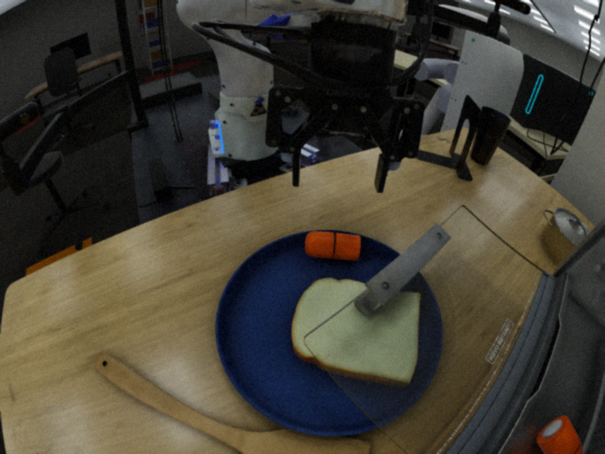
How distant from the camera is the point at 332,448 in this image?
0.609ft

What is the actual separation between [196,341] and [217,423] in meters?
0.09

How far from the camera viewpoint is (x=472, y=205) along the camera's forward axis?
17.26 inches

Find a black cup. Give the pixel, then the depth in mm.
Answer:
(490, 128), 476 mm

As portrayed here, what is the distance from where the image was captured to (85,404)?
0.18m

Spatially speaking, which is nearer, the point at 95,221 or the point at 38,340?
the point at 38,340

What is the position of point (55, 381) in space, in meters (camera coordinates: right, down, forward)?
(-0.298, 0.187, 0.191)

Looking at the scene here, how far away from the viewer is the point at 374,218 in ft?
1.32

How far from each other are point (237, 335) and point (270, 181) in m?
0.27

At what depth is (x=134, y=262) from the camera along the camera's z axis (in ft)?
1.07

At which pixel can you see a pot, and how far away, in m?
(551, 229), 0.348 m

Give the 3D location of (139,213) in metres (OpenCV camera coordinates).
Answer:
(-0.359, -0.029, 0.526)

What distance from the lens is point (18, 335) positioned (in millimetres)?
215

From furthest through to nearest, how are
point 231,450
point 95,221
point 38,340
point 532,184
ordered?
point 95,221 → point 532,184 → point 38,340 → point 231,450

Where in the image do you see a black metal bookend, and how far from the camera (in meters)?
(460, 162), 0.491 meters

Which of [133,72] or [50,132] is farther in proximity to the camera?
[133,72]

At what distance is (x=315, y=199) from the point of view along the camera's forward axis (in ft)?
1.41

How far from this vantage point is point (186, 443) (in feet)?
0.60

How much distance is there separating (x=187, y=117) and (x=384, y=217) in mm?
815

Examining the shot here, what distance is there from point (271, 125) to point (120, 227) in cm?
166.9
